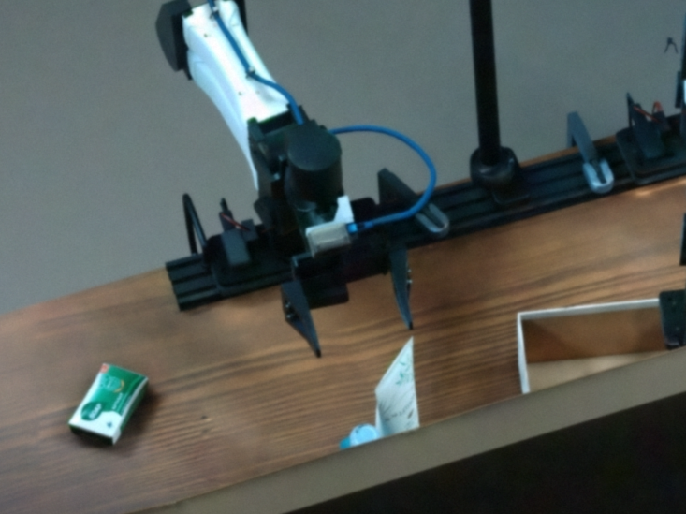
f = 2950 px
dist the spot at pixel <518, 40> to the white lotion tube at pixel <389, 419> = 1.5 m
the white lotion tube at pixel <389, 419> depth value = 3.1 m
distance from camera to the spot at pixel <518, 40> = 4.5 m
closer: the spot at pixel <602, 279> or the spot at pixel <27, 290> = the spot at pixel <602, 279>
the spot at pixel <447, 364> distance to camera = 3.3 m
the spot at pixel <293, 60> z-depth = 4.5 m
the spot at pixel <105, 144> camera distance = 4.5 m
